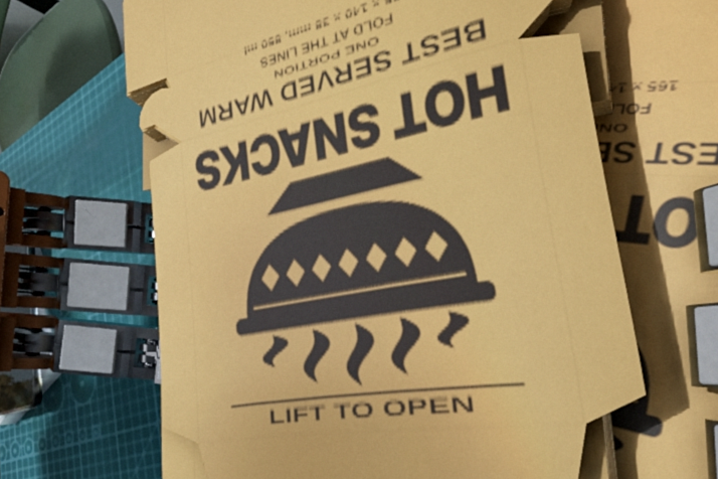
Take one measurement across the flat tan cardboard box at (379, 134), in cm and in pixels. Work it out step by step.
Physical size ≈ 20.0 cm
Opposite edges: (157, 156), (593, 113)
Size in the image = √((593 − 157)² + (156 − 113)²) = 438 px
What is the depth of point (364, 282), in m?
0.228
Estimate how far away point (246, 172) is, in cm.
25.6
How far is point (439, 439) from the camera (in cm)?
21.0
